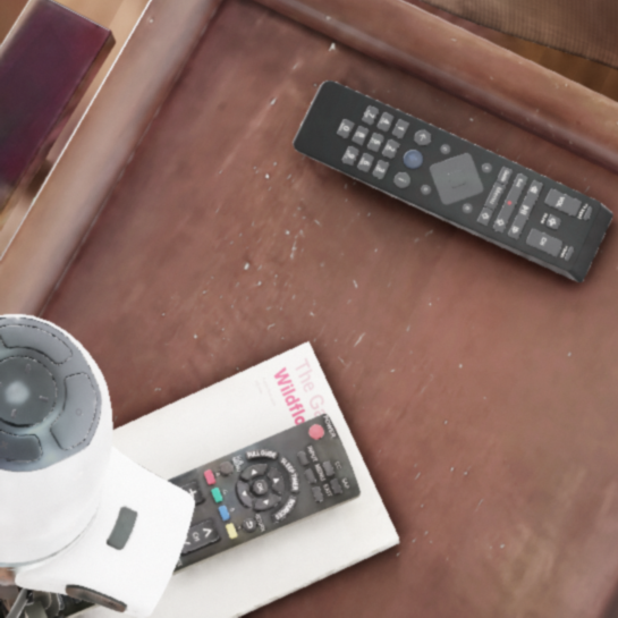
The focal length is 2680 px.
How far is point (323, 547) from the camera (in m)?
1.46
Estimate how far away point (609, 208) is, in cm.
151.4
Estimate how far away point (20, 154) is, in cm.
212.2
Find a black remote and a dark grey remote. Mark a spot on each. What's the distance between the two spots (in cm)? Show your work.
Black remote: at (286, 464), depth ≈ 145.3 cm
Dark grey remote: at (502, 204), depth ≈ 149.8 cm
Difference across the image ≈ 18.6 cm
Depth difference = 149.8 - 145.3 = 4.5 cm
Distance = sqrt(difference across the image^2 + depth difference^2) = sqrt(18.6^2 + 4.5^2) = 19.1 cm
